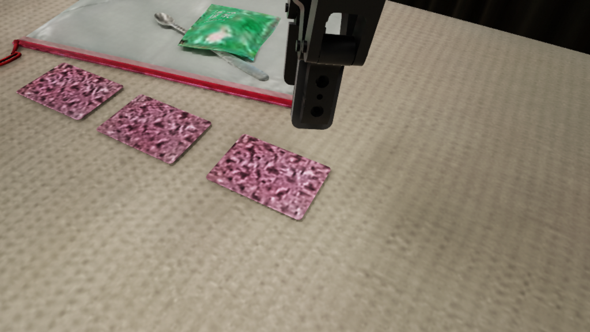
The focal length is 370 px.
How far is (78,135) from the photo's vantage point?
33.2 cm

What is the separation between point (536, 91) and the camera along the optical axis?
0.385 meters

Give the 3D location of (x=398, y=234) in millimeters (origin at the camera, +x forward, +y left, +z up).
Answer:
(272, -76, -50)

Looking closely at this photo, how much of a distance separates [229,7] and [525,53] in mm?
359

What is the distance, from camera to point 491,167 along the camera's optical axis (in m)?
0.316

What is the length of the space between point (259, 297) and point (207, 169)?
118 millimetres

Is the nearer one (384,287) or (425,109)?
(384,287)

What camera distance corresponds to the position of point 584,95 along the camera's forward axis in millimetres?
381

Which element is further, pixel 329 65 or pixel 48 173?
pixel 48 173

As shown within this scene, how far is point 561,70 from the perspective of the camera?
0.410 meters

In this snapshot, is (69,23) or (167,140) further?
(69,23)

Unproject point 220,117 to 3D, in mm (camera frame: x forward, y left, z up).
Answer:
(350, 70, 46)

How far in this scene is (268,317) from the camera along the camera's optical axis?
232 millimetres

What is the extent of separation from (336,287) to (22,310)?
0.198 m

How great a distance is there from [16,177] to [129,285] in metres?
0.145

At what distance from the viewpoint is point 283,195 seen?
0.290m

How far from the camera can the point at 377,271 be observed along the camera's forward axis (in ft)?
0.831
